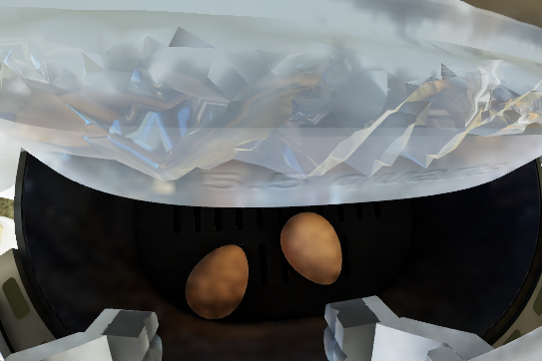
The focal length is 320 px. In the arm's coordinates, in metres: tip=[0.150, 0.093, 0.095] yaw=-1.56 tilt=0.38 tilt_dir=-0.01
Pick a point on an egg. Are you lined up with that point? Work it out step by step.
Egg: pixel (213, 292)
Going straight down, the gripper lands at: (242, 299)
Gap right in the image ≈ -0.017 m
Gap up in the image ≈ 0.007 m
Image right, in the arm's axes = (cos(yaw), sin(yaw)) = (cos(-1.56), sin(-1.56)) = (0.011, -1.000)
Image up, in the arm's axes = (-sin(yaw), cos(yaw)) = (1.000, 0.011)
Move = gap right × image right + gap up × image up = -0.017 × (0.011, -1.000) + 0.007 × (1.000, 0.011) = (0.007, 0.017) m
New position = tip + move = (0.150, 0.093) + (0.007, 0.017) = (0.157, 0.110) m
Length of the move = √(0.007² + 0.017²) = 0.018 m
Lined up (within 0.02 m)? 0.018 < 0.02, so yes
